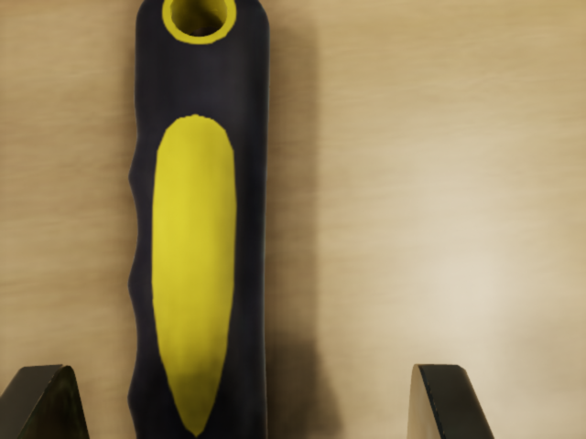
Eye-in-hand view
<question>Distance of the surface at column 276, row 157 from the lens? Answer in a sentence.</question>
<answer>The distance between the camera and the surface at column 276, row 157 comes out to 12.0 centimetres.</answer>
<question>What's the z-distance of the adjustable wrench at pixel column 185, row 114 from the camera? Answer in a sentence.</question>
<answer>The distance between the lens and the adjustable wrench at pixel column 185, row 114 is 10.0 centimetres.</answer>
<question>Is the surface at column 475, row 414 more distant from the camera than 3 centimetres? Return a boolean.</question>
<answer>True</answer>
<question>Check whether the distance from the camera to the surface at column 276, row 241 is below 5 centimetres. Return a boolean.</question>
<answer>False</answer>
